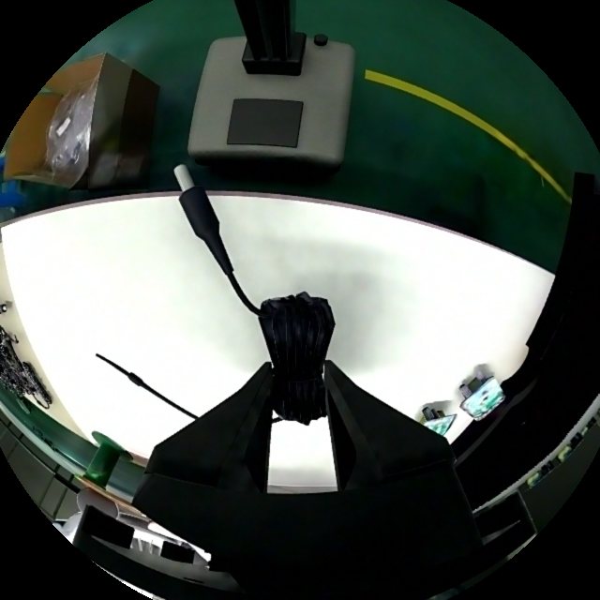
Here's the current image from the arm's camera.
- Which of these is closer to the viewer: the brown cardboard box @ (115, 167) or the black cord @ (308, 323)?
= black cord
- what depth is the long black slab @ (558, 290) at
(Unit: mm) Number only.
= 111
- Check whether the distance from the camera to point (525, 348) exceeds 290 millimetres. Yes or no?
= No.
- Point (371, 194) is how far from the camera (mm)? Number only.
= 762
